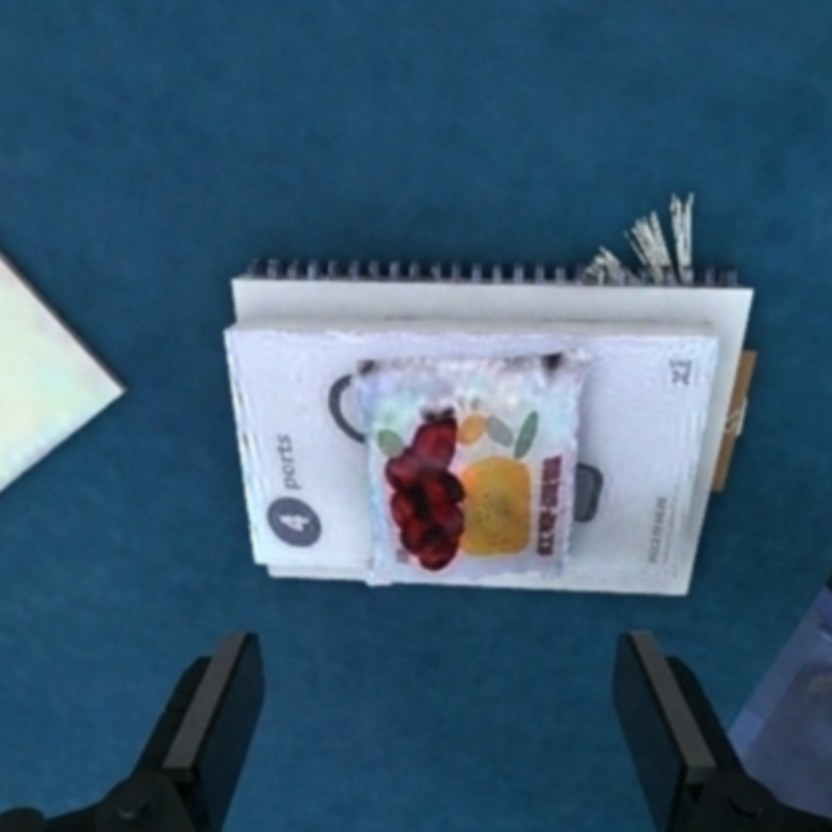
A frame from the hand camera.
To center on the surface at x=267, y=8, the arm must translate left.
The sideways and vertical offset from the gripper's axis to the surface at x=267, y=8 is 6.3 centimetres to the left and 16.6 centimetres up.
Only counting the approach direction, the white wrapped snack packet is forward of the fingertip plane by 8.7 centimetres.
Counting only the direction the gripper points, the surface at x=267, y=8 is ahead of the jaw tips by 14.6 centimetres.
